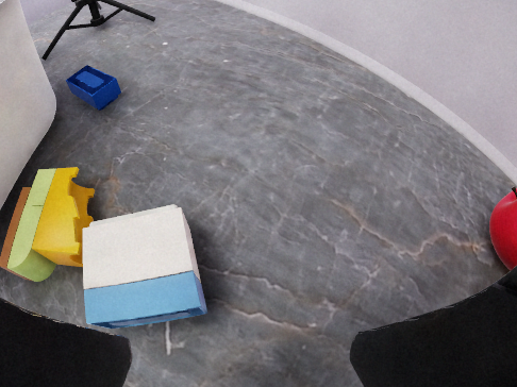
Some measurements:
Looking down the gripper's axis, the fingertips are behind the pale green curved brick at (30, 258) by 0.056 m.
The blue brick at (107, 87) lies roughly 0.251 m from the fingertips.
Along the tool axis, the amber brick at (65, 203) sits beyond the tool tip by 0.078 m.
